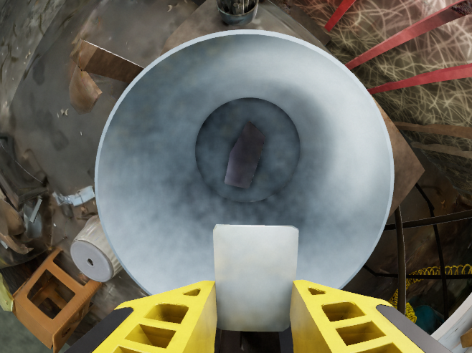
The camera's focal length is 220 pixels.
> Please report the distance between the lens and the white rectangular slab.
1. 0.047 m
2. 0.074 m
3. 0.029 m
4. 0.118 m
2. 0.074 m
> I'm curious how long the flat angular block at [252, 149] is.
1. 0.101 m
2. 0.041 m
3. 0.064 m
1. 0.101 m
> Can you estimate how wide the flat angular block at [252, 149] actually is?
1. 0.092 m
2. 0.046 m
2. 0.046 m
